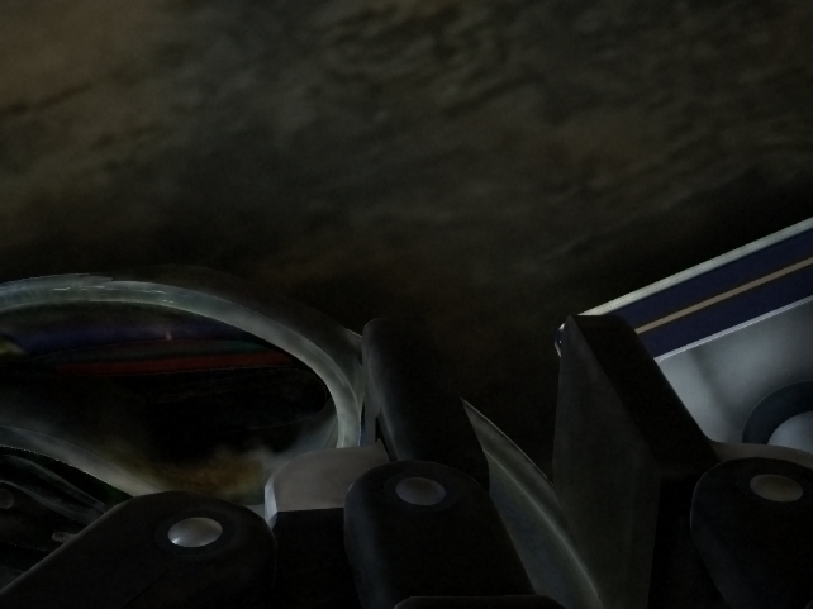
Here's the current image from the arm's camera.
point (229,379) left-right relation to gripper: Left.
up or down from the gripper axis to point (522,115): Down.
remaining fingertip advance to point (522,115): 22.7 centimeters.
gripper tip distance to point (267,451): 25.8 centimeters.
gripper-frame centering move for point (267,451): Left: 1.4 centimeters, down: 12.2 centimeters.
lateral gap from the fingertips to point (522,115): Right: 5.0 centimeters.
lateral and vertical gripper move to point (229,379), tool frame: Left: 2.4 centimeters, down: 10.4 centimeters.
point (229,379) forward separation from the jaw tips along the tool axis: 23.4 centimeters.
